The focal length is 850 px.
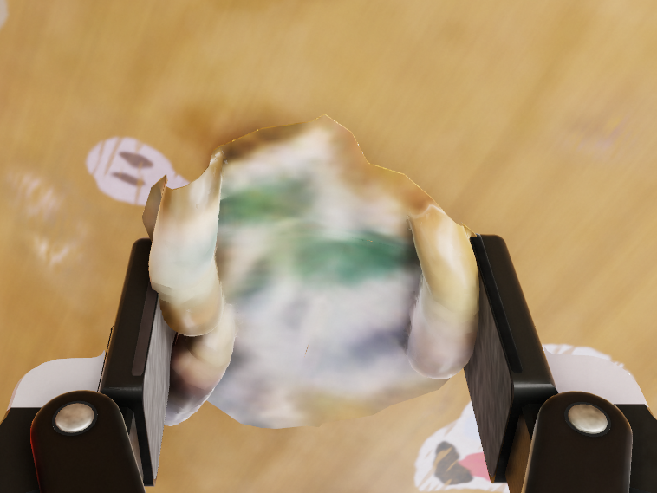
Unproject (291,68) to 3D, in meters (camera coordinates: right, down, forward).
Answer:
(-0.007, -0.035, 0.164)

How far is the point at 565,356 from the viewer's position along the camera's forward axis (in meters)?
0.128

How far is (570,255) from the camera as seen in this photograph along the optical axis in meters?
0.196

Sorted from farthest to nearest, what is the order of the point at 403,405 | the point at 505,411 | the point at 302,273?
the point at 403,405, the point at 302,273, the point at 505,411

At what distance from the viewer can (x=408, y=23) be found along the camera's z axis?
160 mm

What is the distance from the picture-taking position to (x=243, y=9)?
156 millimetres

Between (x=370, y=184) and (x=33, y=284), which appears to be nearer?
(x=370, y=184)

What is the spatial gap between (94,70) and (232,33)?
28 millimetres

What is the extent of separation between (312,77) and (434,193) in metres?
0.038

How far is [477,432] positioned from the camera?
23.2 cm

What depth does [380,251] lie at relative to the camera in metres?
0.148

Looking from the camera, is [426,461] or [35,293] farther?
[426,461]

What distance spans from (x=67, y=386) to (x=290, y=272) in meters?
0.045

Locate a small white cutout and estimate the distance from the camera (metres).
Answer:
(256, 241), 0.145 metres

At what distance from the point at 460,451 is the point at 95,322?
105 mm

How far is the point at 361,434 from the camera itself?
0.230m

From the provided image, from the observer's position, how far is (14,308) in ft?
0.647

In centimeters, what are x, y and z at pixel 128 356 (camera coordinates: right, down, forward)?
(-2.9, 1.6, 12.2)
